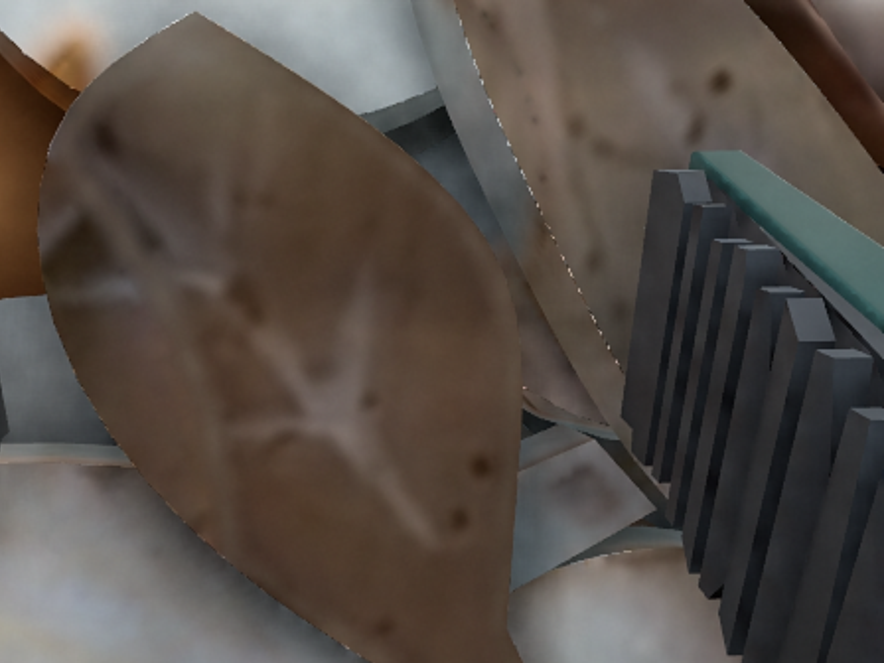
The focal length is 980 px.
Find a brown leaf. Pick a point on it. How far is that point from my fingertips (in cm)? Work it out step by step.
Where the fingertips would meet: at (321, 300), depth ≈ 8.2 cm
Brown leaf: at (253, 391), depth ≈ 8.9 cm
Ahead = object depth - fingertip depth = 8.9 - 8.2 = 0.7 cm
Right of the fingertips ≈ -0.7 cm
Down from the fingertips ≈ 0.8 cm
Total distance = √(ahead² + right² + down²) = √(0.7² + (-0.7)² + 0.8²) = 1.3 cm
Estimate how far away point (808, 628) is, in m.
0.052
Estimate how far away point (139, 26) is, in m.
0.095
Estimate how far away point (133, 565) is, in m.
0.099
